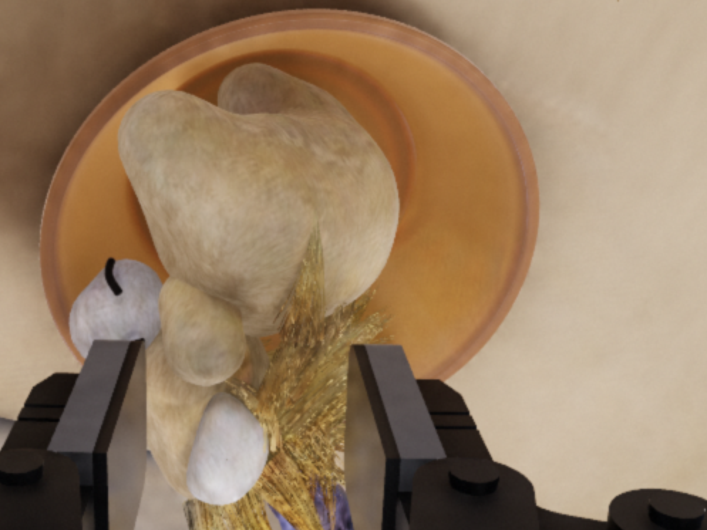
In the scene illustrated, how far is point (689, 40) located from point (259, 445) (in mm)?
103

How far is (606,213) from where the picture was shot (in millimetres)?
222

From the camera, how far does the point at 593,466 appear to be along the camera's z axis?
0.862ft

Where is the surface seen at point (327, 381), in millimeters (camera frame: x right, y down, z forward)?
(-4, 18, 175)

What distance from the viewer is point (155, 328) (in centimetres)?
17.5

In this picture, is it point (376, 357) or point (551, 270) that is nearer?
point (376, 357)

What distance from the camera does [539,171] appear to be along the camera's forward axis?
0.699ft

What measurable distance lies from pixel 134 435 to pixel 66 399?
1.0cm

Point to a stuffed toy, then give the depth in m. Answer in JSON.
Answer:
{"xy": [303, 191], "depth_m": 0.152}

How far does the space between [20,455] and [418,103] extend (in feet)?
0.33

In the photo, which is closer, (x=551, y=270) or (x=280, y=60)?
(x=280, y=60)

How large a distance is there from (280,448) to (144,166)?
1.90 inches

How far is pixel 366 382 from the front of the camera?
0.14 m

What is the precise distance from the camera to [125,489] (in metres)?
0.14

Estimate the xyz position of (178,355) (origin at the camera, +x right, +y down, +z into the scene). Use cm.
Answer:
(-2.4, 1.3, 15.6)

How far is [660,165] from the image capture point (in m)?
0.22

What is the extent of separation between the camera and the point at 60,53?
182mm
